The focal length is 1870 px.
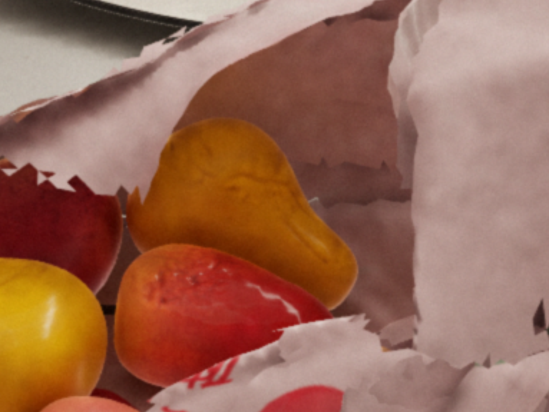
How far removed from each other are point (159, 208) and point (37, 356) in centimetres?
8.7

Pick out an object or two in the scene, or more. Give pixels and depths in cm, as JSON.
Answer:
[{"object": "yellow fake pear", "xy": [40, 315], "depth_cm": 57.8}]

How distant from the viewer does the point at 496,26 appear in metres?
0.525

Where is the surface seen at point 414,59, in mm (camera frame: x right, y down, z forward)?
(40, -42, 529)

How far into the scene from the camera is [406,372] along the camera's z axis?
44.4 cm

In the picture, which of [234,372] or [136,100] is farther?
[136,100]

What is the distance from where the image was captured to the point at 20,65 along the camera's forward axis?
0.830 meters

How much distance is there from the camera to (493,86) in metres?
0.509

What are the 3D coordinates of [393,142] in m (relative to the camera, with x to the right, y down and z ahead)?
(0.045, -0.024, 0.705)

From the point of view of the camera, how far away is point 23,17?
0.869 m

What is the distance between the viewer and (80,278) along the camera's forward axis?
63.7cm

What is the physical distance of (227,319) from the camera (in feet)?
1.954

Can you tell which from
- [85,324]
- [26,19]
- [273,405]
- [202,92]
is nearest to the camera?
[273,405]

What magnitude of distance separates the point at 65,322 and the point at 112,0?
0.959ft

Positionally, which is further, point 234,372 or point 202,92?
point 202,92

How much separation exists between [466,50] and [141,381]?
0.179 meters

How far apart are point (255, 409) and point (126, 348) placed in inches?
5.03

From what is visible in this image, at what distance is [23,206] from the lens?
2.115 feet
